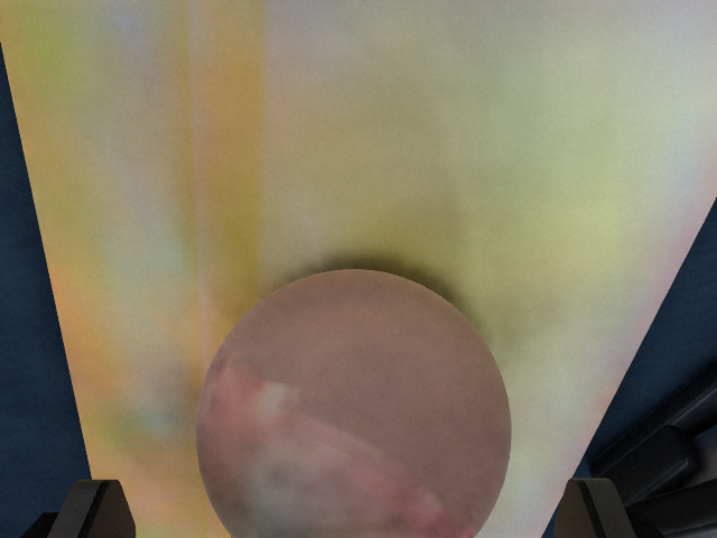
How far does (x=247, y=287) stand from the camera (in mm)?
141

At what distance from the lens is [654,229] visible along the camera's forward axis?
0.133 m

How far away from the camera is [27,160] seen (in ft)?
0.401

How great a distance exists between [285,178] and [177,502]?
0.120 meters

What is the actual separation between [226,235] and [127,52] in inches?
1.66

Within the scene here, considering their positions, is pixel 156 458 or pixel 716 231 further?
pixel 156 458

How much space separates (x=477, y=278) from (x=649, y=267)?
40mm

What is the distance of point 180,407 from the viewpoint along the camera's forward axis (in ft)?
0.538

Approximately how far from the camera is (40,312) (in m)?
0.153

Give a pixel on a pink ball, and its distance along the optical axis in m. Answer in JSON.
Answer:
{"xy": [323, 451], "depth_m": 0.092}

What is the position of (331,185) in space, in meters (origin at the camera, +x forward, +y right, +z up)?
(0.126, -0.006, 0.018)

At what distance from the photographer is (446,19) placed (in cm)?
10.7

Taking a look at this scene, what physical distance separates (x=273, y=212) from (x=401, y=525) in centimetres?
6.9

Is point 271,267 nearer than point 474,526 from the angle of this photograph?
No

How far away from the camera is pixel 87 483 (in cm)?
10.8

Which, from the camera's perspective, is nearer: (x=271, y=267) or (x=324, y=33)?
(x=324, y=33)

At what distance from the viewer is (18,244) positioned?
14.1 cm

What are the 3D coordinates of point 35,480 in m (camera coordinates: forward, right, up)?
(0.192, -0.104, -0.068)
